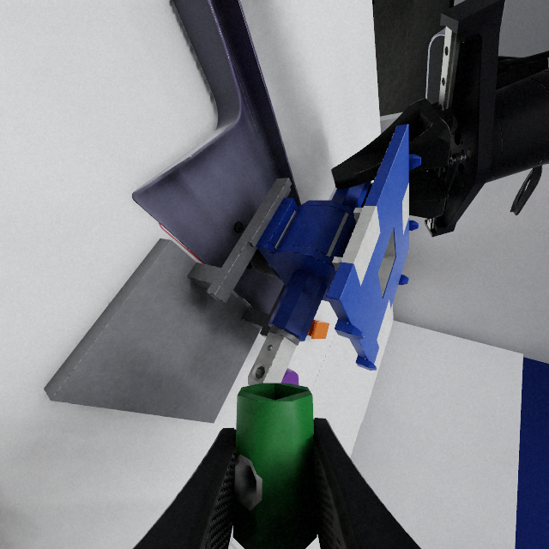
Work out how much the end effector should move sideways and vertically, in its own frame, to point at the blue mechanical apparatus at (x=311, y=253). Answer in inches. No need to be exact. 1 in to the right and 3 in up.
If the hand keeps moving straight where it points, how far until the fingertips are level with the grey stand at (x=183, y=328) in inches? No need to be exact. Roughly 3 in.
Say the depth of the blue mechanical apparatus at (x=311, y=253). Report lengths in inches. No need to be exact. Roughly 6 in.
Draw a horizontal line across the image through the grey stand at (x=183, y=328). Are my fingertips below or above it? Below.
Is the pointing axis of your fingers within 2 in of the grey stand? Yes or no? No.
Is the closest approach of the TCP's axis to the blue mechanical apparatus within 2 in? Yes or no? No.
